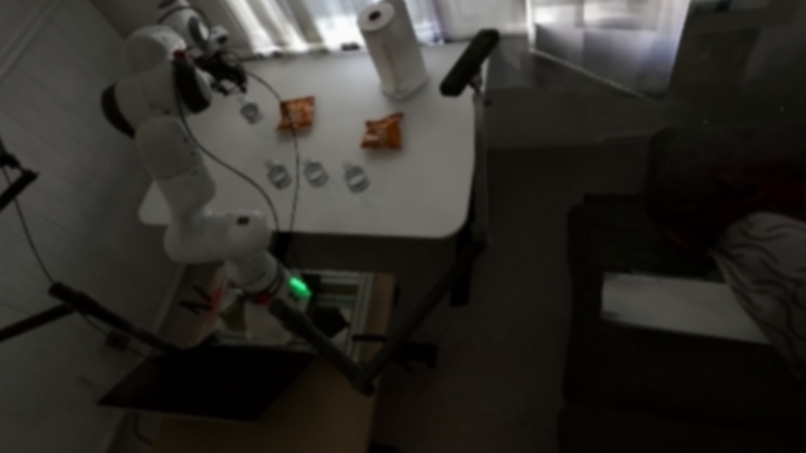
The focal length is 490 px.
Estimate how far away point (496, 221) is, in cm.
219.7
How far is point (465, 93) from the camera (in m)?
1.629
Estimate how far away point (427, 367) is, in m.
1.949
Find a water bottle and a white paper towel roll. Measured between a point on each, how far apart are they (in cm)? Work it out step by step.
Water bottle: pixel (359, 186), depth ~ 138.7 cm
White paper towel roll: pixel (385, 17), depth ~ 149.0 cm
Offset across the image ~ 52.6 cm
Depth offset = 149.0 - 138.7 = 10.3 cm
Distance = sqrt(offset across the image**2 + depth offset**2) = sqrt(52.6**2 + 10.3**2) = 53.6 cm
